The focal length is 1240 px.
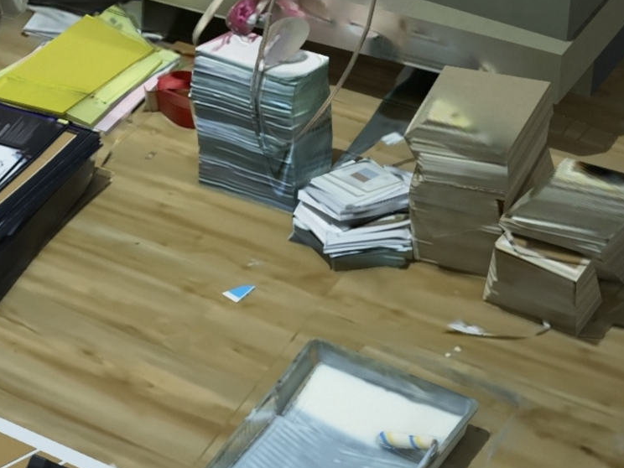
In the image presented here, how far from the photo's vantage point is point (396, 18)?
239.5cm

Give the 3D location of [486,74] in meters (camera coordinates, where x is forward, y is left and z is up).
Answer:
(2.202, -0.310, 0.284)

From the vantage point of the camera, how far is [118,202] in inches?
93.60

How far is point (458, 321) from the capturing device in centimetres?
209.0

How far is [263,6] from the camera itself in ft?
7.575

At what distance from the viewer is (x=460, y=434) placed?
6.174ft

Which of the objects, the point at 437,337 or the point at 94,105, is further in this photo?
the point at 94,105

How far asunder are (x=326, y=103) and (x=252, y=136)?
155 mm

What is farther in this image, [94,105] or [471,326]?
[94,105]

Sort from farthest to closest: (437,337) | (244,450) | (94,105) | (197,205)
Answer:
(94,105)
(197,205)
(437,337)
(244,450)

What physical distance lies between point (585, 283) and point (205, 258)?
26.60 inches

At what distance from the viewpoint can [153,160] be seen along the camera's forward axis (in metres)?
2.474

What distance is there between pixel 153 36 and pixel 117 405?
112.2 cm

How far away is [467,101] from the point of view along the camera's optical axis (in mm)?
2140

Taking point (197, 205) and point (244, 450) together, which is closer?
point (244, 450)

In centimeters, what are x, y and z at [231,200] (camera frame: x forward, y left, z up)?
(236.6, 15.4, 6.5)

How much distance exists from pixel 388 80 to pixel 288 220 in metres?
0.498

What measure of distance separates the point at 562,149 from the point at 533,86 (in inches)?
11.85

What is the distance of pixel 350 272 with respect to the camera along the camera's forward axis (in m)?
2.195

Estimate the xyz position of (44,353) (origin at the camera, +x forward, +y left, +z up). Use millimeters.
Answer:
(2081, 452, -202)

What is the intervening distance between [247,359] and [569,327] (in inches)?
20.89

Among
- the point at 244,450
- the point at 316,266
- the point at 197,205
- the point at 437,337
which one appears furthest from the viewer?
the point at 197,205

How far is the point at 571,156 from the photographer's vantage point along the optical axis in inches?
95.03
